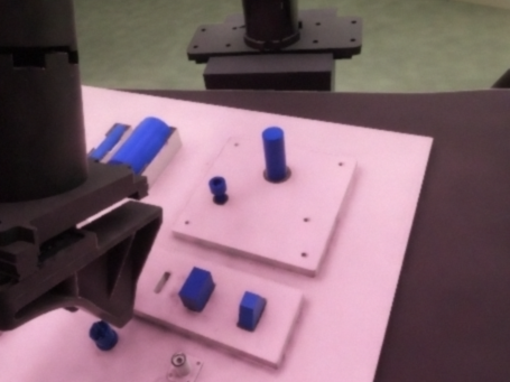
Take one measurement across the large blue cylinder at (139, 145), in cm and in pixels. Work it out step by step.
Real size: about 2.8 cm
Edge pixels: (129, 136), (154, 157)
Size in the image = sqrt((154 - 129)^2 + (157 - 136)^2) = 33 px
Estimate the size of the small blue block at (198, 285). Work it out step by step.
Real size: about 2.6 cm
Edge pixels: (187, 306), (206, 271)
Size in the image = sqrt((206 - 187)^2 + (306 - 271)^2) = 40 px
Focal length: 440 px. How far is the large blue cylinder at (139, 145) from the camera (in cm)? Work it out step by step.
Distance from the camera = focal length * real size / size in the image = 440 * 2.8 / 33 = 37.3 cm
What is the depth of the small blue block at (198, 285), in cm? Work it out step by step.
Distance from the camera = focal length * real size / size in the image = 440 * 2.6 / 40 = 28.6 cm
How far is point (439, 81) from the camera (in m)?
1.593
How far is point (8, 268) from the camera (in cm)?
14.6
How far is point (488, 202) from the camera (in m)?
0.316
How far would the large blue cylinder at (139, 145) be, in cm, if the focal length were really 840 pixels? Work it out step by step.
Distance from the camera = focal length * real size / size in the image = 840 * 2.8 / 33 = 71.3 cm
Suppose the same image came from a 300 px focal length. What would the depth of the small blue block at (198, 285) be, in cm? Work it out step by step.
Distance from the camera = focal length * real size / size in the image = 300 * 2.6 / 40 = 19.5 cm
